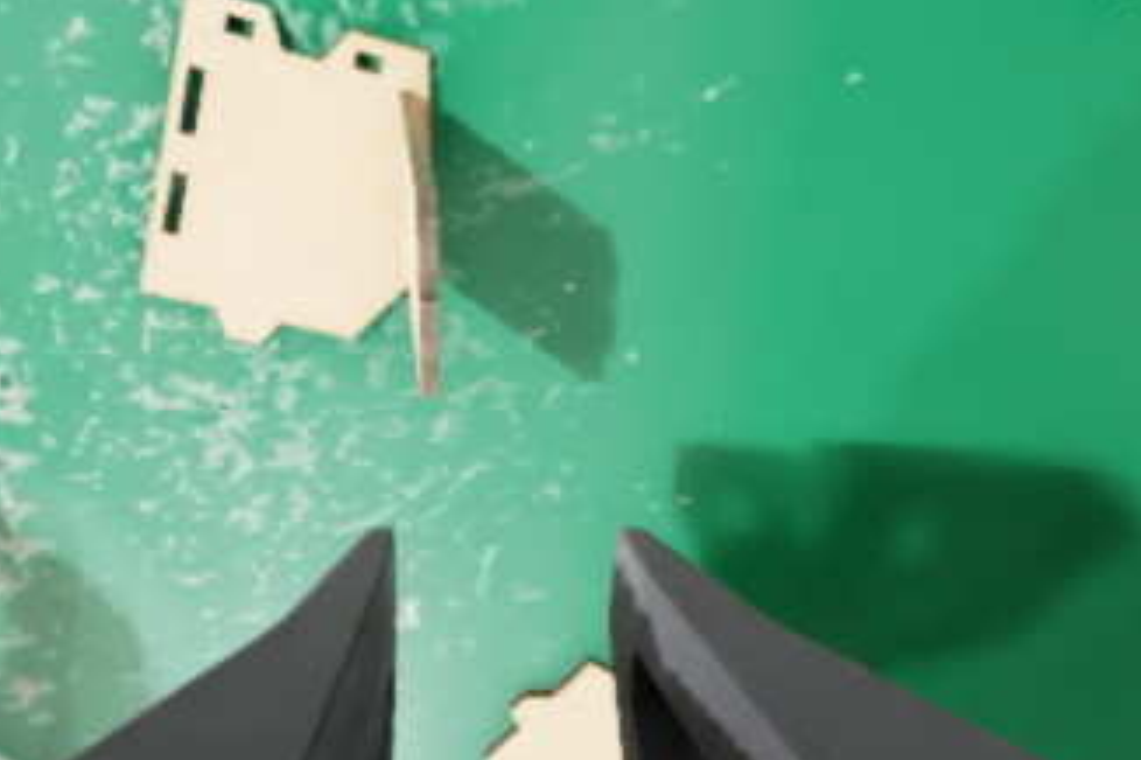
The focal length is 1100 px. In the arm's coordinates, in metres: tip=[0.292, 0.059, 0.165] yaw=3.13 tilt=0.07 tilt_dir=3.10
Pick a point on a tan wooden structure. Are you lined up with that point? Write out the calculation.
Tan wooden structure: at (418, 169)
Where the gripper would land: (443, 251)
Offset right in the image ~ -0.006 m
Offset up in the image ~ 0.031 m
Image right, in the arm's axes = (cos(yaw), sin(yaw)) = (cos(3.13), sin(3.13)) = (-1.000, 0.012)
Image up, in the arm's axes = (-sin(yaw), cos(yaw)) = (-0.012, -1.000)
Move = offset right * image right + offset up * image up = -0.006 * (-1.000, 0.012) + 0.031 * (-0.012, -1.000) = (0.006, -0.031) m
Goal = tip + move = (0.292, 0.059) + (0.006, -0.031) = (0.298, 0.028) m
Distance to move = sqrt(0.006**2 + (-0.031)**2) = 0.032 m
Lined up (within 0.02 m)? 0.032 >= 0.02, so no
